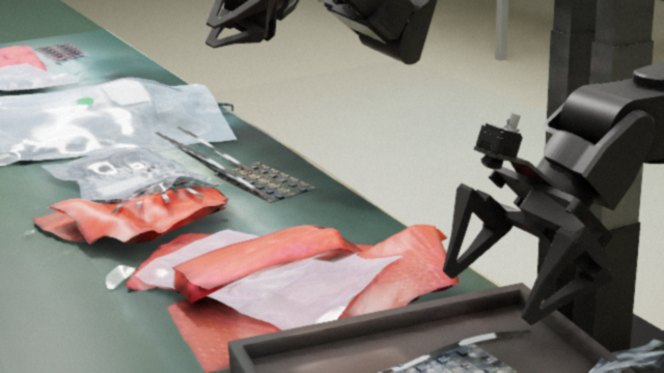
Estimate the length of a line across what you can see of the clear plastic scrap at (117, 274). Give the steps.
Physical span ≈ 3.1 cm
Edges: (106, 284), (129, 266)
Apparent span = √((129 − 106)² + (284 − 266)²) = 29 px
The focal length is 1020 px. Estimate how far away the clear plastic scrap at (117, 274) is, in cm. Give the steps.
Distance = focal length × physical span / apparent span = 1020 × 3.1 / 29 = 109.0 cm
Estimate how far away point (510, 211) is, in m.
0.91
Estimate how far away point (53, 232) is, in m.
1.20
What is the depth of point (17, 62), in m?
1.97
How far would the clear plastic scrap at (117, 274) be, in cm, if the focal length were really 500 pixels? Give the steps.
Distance = focal length × physical span / apparent span = 500 × 3.1 / 29 = 53.4 cm
